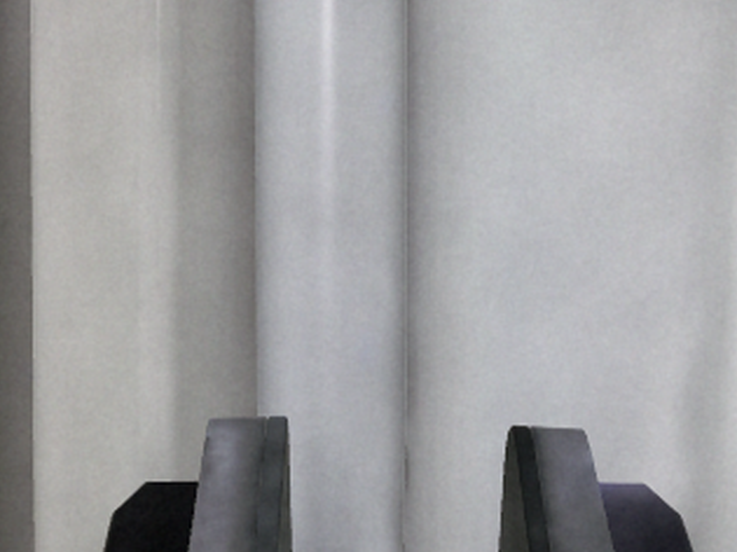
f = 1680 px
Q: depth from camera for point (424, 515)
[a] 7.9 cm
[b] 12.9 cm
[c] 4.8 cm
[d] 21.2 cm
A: d
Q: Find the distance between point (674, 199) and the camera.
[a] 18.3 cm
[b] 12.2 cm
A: a
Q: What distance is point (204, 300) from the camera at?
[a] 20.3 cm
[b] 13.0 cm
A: a
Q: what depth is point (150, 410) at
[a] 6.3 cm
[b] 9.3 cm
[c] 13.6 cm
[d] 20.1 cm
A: d
